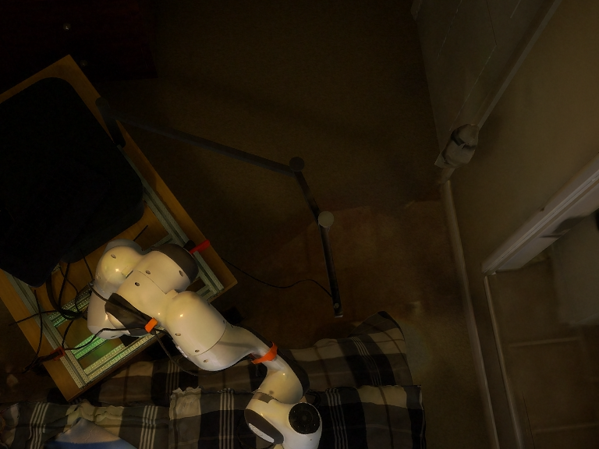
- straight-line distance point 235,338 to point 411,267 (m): 1.6
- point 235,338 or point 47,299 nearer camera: point 235,338
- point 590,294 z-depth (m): 2.5
